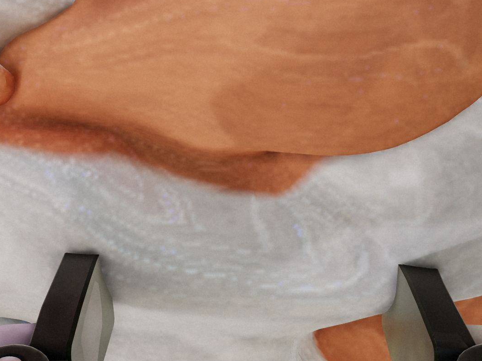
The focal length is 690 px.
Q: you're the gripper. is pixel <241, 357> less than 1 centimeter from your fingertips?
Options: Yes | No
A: No
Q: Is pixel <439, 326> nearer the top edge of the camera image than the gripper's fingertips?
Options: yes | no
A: no
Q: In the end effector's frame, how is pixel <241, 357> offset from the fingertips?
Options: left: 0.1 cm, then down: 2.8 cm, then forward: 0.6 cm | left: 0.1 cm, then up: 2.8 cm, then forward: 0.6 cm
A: left: 0.1 cm, then down: 2.8 cm, then forward: 0.6 cm
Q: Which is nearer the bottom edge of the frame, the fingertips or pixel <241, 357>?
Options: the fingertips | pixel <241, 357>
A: pixel <241, 357>
